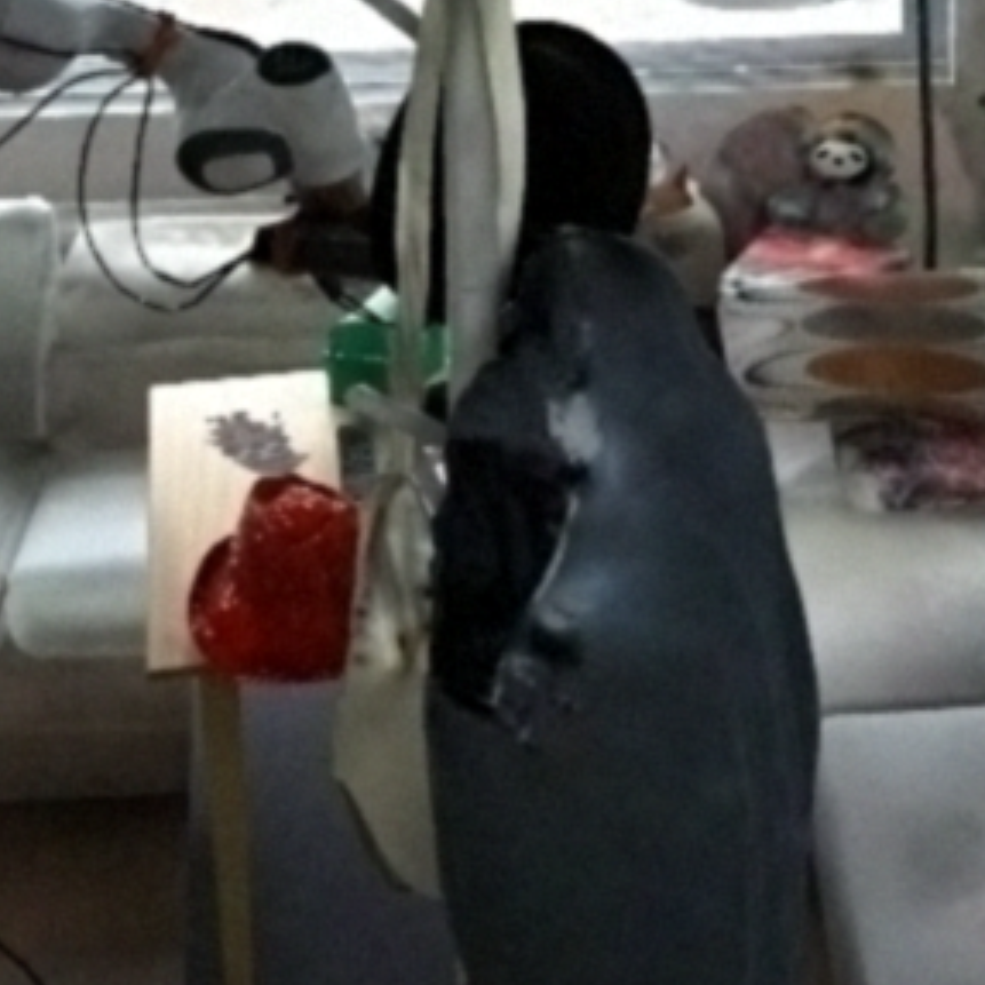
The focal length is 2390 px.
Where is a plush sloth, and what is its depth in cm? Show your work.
Location: (821, 207)
Edges: (839, 114), (839, 236)
Size in the image = 236 - 114 = 122 px
Real size: about 20.4 cm
Depth = focal length * real size / size in the image = 2390 * 20.4 / 122 = 399.6 cm
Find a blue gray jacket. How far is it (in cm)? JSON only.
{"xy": [616, 832], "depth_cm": 169.9}
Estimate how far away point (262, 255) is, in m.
2.376
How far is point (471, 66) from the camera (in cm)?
166.4
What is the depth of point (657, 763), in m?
1.723
